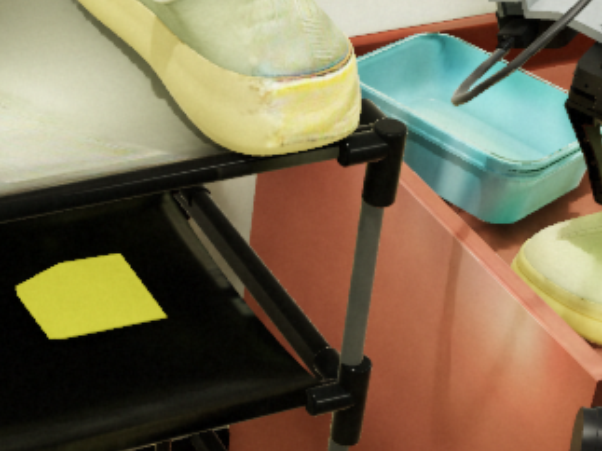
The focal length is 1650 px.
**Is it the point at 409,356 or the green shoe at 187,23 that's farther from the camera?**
The point at 409,356

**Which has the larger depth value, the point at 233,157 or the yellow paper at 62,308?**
The yellow paper at 62,308

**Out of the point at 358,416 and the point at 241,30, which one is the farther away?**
The point at 358,416

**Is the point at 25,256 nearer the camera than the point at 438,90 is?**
Yes

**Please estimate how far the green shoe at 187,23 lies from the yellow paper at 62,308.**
Approx. 25.0 centimetres

